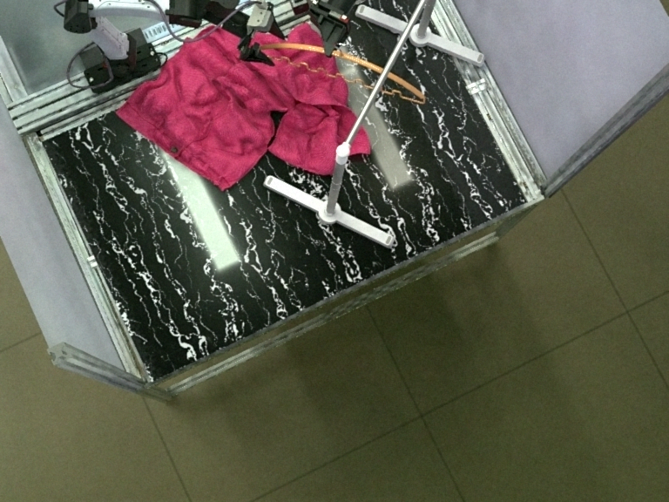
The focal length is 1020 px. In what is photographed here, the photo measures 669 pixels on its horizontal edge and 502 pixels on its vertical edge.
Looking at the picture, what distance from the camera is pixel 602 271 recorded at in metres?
3.508

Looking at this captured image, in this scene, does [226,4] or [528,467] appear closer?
[226,4]

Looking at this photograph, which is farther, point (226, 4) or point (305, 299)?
point (305, 299)

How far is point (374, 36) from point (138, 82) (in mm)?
659

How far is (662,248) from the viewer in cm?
353.6

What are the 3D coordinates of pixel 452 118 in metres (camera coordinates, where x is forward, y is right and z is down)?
(2.780, 0.323, -0.361)

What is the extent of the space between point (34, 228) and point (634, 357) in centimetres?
214.1

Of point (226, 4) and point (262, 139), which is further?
point (262, 139)

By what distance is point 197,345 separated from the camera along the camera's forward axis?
262.5 cm

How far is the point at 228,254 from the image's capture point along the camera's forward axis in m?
2.674

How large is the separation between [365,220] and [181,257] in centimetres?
49.6

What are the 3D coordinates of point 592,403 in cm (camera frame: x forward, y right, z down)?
(342.2, 87.0, 51.2)

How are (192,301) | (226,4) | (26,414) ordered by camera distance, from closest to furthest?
(226,4)
(192,301)
(26,414)

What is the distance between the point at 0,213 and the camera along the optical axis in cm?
182.7

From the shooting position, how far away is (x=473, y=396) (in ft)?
11.165

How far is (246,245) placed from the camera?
2.681 m

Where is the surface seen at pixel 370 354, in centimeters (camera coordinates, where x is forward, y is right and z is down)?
(340.9, 12.1, 34.7)

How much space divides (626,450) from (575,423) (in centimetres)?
19.3

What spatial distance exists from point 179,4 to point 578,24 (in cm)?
89.4

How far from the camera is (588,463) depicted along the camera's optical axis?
338.4cm

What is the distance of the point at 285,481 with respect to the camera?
3.316m

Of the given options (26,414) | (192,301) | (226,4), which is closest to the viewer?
(226,4)

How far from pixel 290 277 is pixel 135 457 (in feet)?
3.345
